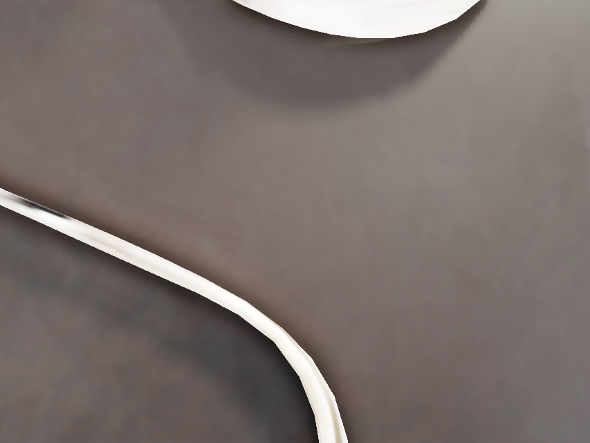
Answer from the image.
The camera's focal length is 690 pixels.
Input: What distance is there between the white strip seen at (326, 432) and the surface at (318, 405) in inches?
Output: 0.2
Input: From where this photo was taken, how far away is the white strip seen at (326, 432) in inches?
Output: 4.1
Input: Estimate depth: the surface at (266, 325). Measure in inches.
Output: 4.2
Input: Find the distance between the surface at (353, 34) and the camera. Measure in inches.
Output: 4.4
